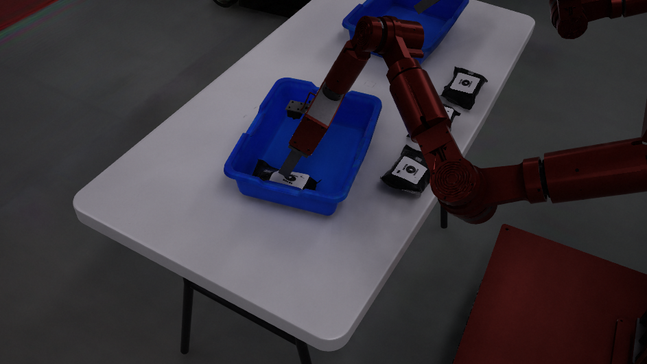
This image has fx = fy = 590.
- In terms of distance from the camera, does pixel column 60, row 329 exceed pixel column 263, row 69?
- Yes.
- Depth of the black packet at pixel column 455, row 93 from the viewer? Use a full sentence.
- Relative to the camera, the black packet at pixel column 455, row 93 sits at a depth of 4.5 feet.
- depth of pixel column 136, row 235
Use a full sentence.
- Looking through the camera, pixel column 136, row 235 is about 3.5 feet away.
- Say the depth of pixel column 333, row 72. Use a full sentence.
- Pixel column 333, row 72 sits 3.1 feet from the camera.
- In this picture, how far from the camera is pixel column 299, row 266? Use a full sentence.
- Pixel column 299, row 266 is at a depth of 3.4 feet.
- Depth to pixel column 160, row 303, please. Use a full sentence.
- From the lens, pixel column 160, row 303 is about 6.1 feet away.
